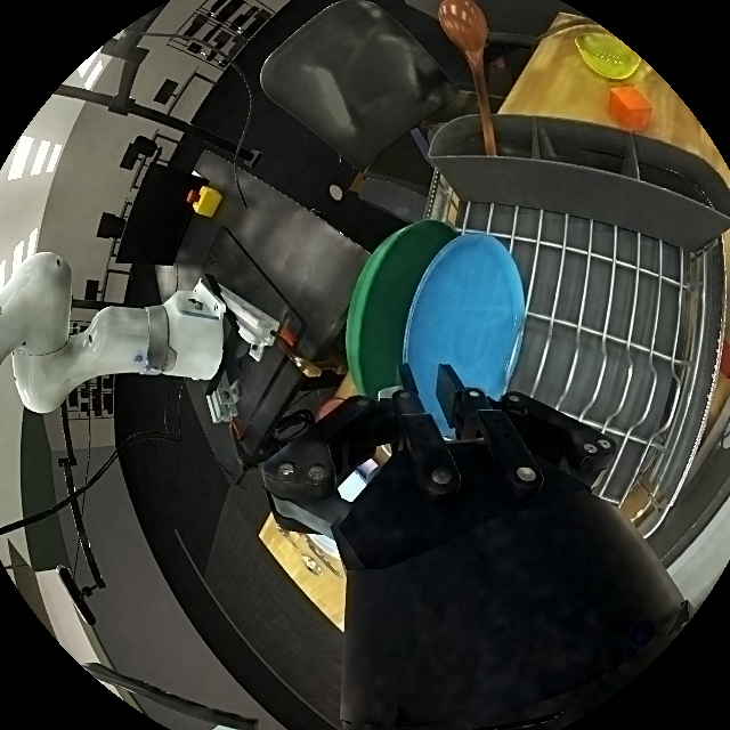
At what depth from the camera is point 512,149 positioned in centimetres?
21.3

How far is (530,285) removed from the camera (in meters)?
0.261

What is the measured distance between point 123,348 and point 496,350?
1.642 ft

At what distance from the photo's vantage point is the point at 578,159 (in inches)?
6.93

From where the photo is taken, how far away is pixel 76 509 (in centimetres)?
41.6

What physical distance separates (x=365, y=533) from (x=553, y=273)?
0.321 meters

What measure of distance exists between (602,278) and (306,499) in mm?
340

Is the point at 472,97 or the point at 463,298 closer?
the point at 463,298

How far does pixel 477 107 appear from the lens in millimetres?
506

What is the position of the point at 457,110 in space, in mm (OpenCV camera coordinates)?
(258, -707, 536)

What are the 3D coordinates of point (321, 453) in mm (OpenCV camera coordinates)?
(-14, 28, 87)

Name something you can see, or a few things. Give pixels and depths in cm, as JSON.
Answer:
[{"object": "black rectangular panel", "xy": [156, 203], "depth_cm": 63.8}, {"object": "brown wooden spoon", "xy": [491, 151], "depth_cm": 20.8}, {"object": "cutlery caddy", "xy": [585, 184], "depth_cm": 15.7}, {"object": "stop button", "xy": [209, 197], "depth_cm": 62.9}]

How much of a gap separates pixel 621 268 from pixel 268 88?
87.8 cm

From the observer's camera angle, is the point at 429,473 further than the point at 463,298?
No

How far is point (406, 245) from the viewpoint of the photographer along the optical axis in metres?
0.222

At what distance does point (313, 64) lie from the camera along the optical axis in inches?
17.20

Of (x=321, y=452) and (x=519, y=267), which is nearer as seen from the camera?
(x=321, y=452)

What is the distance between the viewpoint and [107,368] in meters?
0.316
